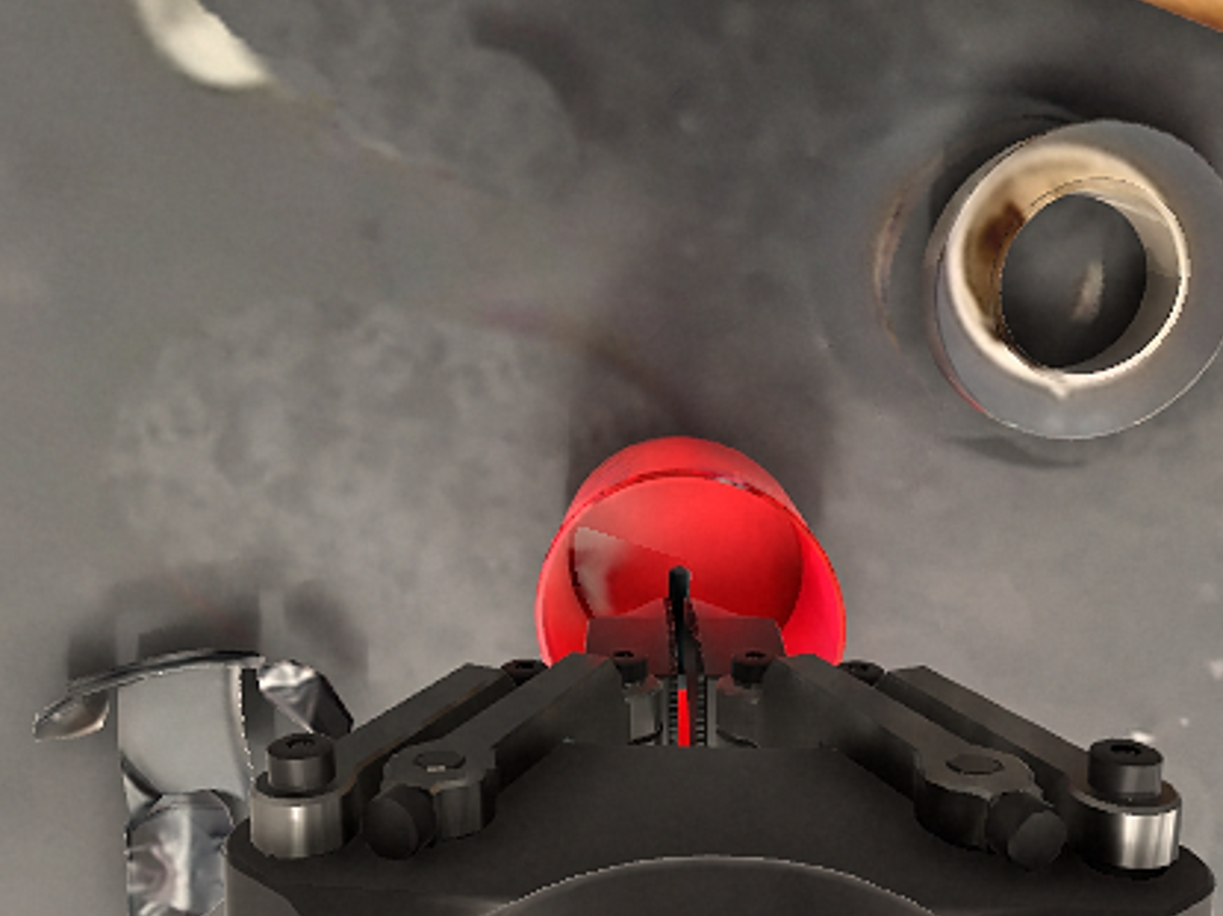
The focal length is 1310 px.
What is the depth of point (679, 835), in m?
0.126
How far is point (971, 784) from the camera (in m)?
0.122
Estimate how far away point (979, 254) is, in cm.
24.9
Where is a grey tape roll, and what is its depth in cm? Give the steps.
Location: (953, 304)
Opposite edges: (964, 397), (1204, 156)
Span in pixels = sqrt((1204 - 964)**2 + (397 - 156)**2) = 340 px
Physical span ~ 6.2 cm
Depth = focal length * physical span / span in pixels = 1310 * 6.2 / 340 = 23.9 cm
